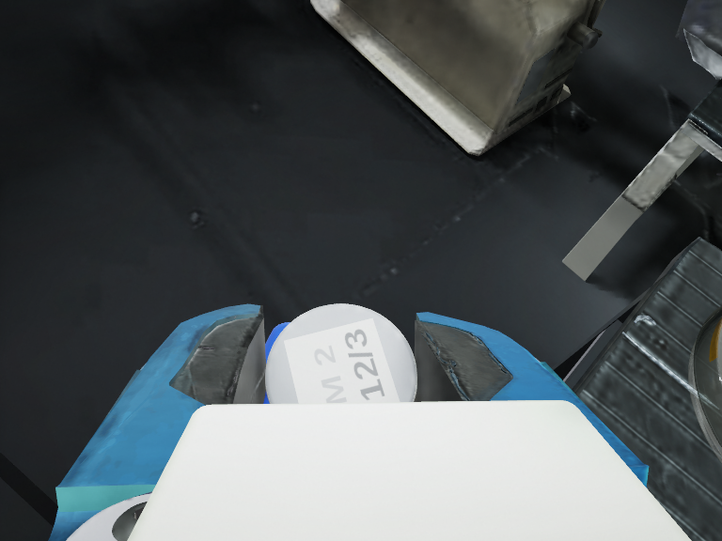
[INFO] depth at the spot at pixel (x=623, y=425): 21.2 cm
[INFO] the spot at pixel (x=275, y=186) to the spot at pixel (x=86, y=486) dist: 36.8 cm
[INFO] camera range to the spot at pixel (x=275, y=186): 43.5 cm
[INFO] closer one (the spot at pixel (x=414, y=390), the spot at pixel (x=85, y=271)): The spot at pixel (x=414, y=390)
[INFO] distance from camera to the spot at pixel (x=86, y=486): 7.9 cm
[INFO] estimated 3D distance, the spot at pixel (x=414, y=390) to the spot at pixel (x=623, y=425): 10.5 cm
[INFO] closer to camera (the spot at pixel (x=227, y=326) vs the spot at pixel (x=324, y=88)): The spot at pixel (x=227, y=326)
